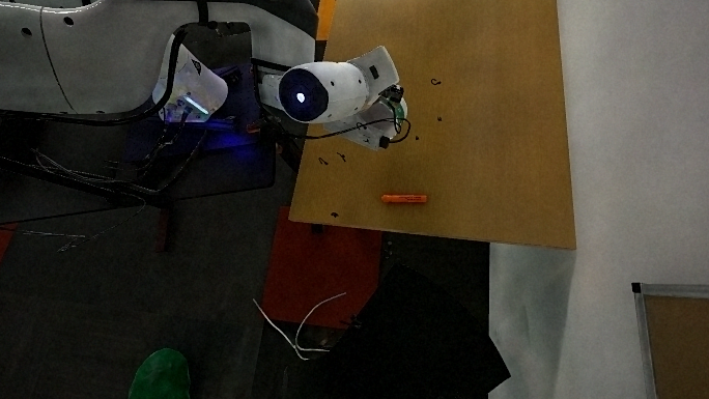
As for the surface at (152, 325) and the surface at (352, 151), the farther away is the surface at (152, 325).
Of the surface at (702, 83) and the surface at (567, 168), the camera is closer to the surface at (702, 83).
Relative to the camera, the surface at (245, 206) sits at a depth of 65.8 inches.
